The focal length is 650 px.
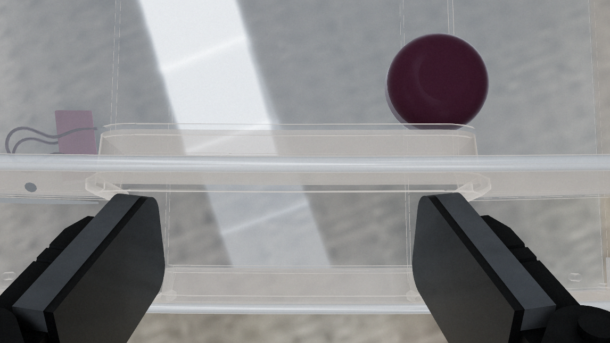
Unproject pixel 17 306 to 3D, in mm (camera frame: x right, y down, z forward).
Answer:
(-42, 20, 94)

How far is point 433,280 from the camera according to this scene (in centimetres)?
12.4

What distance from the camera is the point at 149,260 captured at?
12.5 centimetres

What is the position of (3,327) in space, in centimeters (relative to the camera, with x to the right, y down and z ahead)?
(-4.1, 2.1, 8.8)

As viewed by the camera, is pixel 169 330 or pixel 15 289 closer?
pixel 15 289

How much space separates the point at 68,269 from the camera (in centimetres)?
10.2

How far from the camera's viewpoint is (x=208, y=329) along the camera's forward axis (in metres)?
0.208

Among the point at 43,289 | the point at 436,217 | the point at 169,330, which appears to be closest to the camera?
the point at 43,289

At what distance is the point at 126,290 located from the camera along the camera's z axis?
0.382ft

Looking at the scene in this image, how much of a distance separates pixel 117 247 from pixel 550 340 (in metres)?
0.070

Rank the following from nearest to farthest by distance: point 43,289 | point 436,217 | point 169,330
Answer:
point 43,289 < point 436,217 < point 169,330

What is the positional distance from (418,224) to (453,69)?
1.25 inches

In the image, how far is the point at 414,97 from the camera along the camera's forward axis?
0.130 m

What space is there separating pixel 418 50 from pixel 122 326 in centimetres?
7.8

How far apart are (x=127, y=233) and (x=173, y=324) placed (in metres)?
0.102

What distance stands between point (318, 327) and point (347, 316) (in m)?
0.010

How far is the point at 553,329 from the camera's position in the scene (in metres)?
0.089

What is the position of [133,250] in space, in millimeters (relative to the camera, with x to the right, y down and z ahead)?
(-31, 14, 118)

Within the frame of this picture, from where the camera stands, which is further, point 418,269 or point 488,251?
point 418,269

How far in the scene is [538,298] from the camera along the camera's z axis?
9.7cm

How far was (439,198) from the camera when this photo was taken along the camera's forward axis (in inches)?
4.82

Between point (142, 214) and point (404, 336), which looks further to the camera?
point (404, 336)
